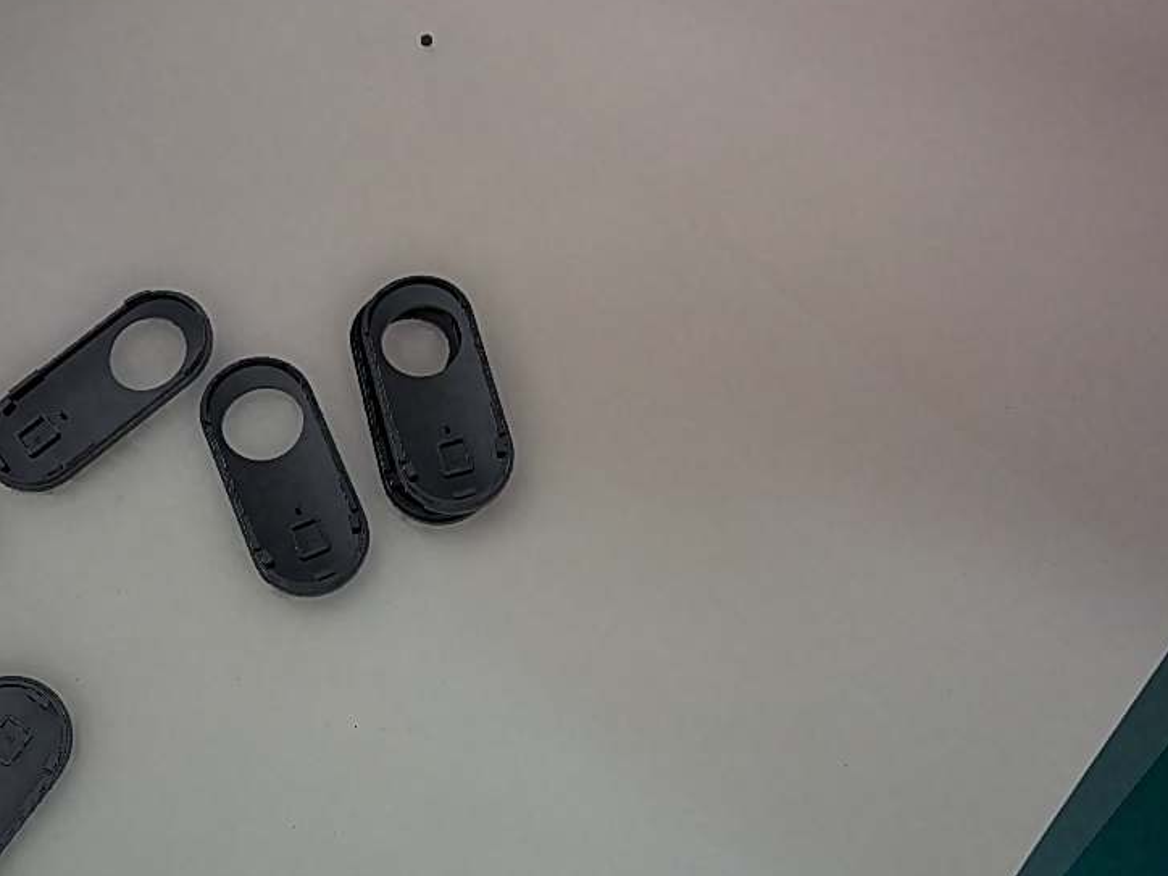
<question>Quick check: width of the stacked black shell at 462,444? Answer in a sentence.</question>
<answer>Measured across, the stacked black shell at 462,444 comes to 1.4 centimeters.</answer>
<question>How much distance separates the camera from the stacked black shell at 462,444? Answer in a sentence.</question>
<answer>As far as I can tell, the stacked black shell at 462,444 is 19.5 centimeters from the camera.</answer>
